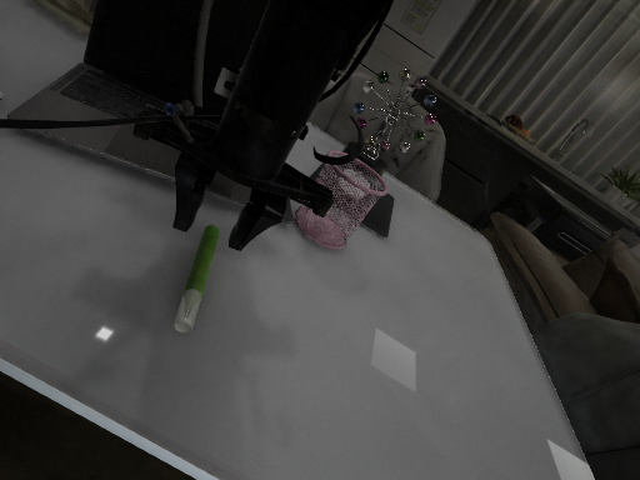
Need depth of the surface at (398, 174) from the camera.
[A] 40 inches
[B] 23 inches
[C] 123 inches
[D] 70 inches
A
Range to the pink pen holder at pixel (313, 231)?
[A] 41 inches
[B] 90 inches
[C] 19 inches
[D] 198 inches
C
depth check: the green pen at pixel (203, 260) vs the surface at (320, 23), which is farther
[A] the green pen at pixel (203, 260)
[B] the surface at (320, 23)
A
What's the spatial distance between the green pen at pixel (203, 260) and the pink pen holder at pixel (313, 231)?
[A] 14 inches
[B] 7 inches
B
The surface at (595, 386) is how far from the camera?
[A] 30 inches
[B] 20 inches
A
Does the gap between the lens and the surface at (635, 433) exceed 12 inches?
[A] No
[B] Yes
B
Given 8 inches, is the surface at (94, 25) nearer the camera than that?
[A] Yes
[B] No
B
